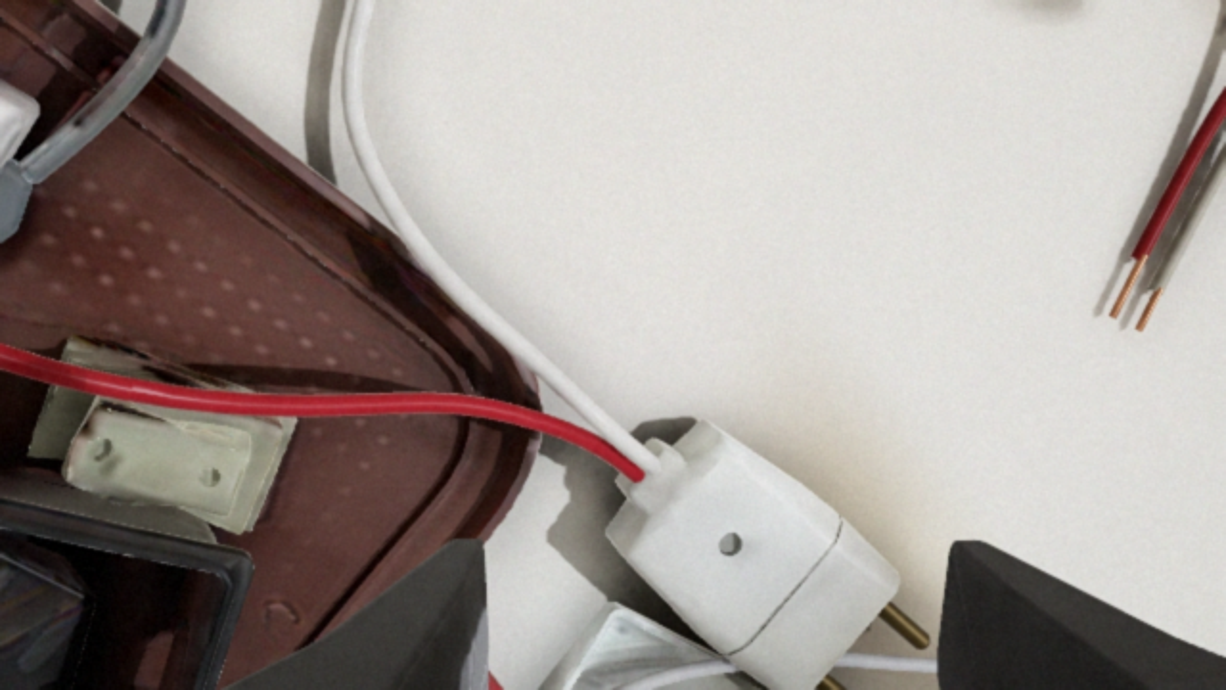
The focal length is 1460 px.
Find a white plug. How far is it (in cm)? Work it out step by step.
Pixel: (828, 587)
Edge pixels: (700, 636), (825, 503)
Span in the image = √((825 - 700)² + (636 - 503)²) = 183 px
Real span ≈ 3.4 cm
Distance from the camera = focal length · real span / span in the image = 1460 · 3.4 / 183 = 27.1 cm
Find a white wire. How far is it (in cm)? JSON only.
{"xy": [558, 378], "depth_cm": 25.1}
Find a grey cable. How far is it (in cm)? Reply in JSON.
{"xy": [104, 114], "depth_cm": 22.6}
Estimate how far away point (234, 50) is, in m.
0.244
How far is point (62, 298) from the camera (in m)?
0.242
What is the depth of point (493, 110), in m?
0.258
